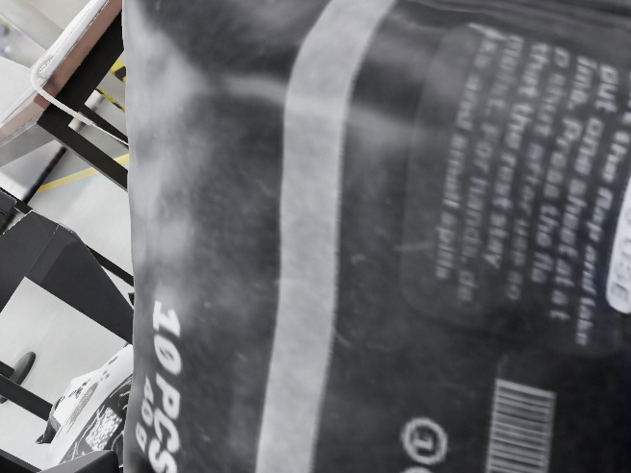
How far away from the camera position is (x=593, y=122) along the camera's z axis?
8.7 centimetres

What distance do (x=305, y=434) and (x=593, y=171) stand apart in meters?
0.042

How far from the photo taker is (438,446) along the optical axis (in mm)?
91

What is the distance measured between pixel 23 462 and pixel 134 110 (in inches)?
9.68

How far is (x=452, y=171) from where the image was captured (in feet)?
0.286

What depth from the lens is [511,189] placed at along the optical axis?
0.087 metres

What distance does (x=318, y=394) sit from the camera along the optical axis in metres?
0.095

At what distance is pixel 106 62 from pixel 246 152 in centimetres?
126.7

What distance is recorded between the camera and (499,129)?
87mm

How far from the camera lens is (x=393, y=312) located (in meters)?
0.091

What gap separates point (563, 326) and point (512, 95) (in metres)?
0.024

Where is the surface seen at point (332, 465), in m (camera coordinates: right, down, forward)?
(0.002, 0.026, 0.094)

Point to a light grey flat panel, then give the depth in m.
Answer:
(1,85), 1.316 m

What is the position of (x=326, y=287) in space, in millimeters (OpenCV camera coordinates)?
(1, 6, 94)

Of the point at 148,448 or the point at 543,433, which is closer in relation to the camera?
the point at 543,433

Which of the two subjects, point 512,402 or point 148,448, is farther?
point 148,448

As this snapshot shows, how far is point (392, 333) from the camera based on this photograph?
0.091m
